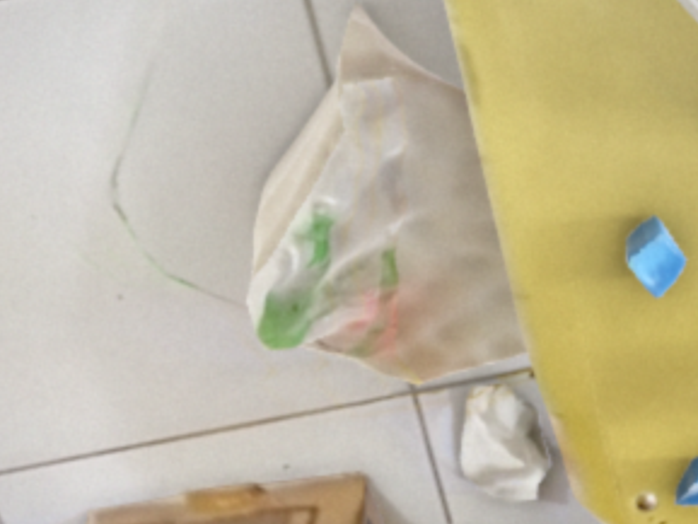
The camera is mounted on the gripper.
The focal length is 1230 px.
Can you tell me whether the blue wax chunk near column 648, row 245 or the white crumpled tissue near column 501, row 445 is closer to the camera? Answer in a sentence.
Answer: Pretty sure it's the blue wax chunk.
So is the point at column 421, row 319 further from the camera than 40 centimeters, would you say? Reply YES or NO.
Answer: YES.
Let me know the depth of the point at column 385, row 22. Tell me briefly.
Answer: Roughly 70.2 centimeters from the viewpoint.
does the camera sit more than 40 centimeters from the point at column 235, row 235
Reply YES or NO.
Answer: YES.
